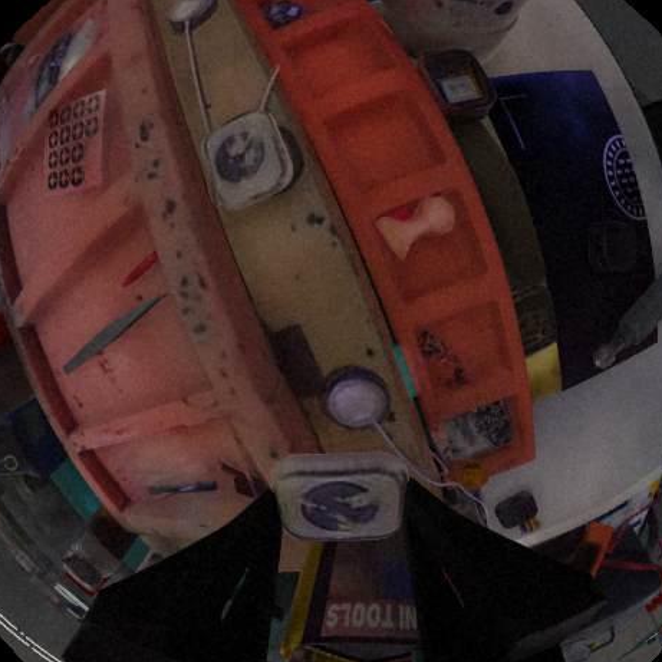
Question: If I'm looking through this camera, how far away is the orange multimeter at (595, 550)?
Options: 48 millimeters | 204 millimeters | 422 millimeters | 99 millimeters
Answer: 204 millimeters

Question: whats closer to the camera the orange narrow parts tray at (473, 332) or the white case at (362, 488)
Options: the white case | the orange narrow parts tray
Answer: the white case

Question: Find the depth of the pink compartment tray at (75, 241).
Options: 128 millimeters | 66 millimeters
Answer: 128 millimeters

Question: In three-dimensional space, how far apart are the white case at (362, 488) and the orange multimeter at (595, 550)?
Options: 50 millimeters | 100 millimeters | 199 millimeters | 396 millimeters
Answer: 396 millimeters

